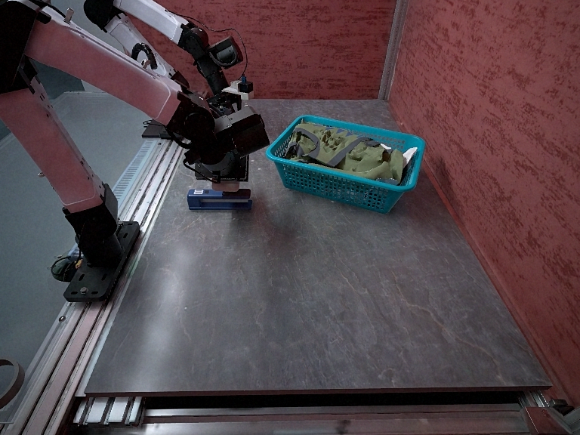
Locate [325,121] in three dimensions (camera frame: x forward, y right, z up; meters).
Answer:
(0.941, 0.100, 0.274)

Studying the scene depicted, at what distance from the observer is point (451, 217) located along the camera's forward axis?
789 millimetres

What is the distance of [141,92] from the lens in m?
0.47

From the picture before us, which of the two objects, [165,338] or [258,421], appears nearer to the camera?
[258,421]

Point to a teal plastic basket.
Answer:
[406, 186]

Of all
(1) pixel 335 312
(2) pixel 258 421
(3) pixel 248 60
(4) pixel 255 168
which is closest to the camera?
(2) pixel 258 421

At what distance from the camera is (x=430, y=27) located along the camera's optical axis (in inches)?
37.84

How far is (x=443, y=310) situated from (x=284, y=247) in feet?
1.07

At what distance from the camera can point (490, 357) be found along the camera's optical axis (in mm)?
532

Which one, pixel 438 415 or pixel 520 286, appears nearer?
pixel 438 415

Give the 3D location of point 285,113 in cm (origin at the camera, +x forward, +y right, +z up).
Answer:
(121.5, -1.8, 38.1)

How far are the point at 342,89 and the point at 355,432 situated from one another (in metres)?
1.22

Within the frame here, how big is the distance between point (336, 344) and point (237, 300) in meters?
0.19

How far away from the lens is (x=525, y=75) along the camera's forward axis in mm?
581

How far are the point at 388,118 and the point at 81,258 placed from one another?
1.04 metres

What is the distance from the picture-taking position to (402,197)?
0.85 m

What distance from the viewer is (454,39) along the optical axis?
0.82m

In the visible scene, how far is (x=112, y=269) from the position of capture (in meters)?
0.62
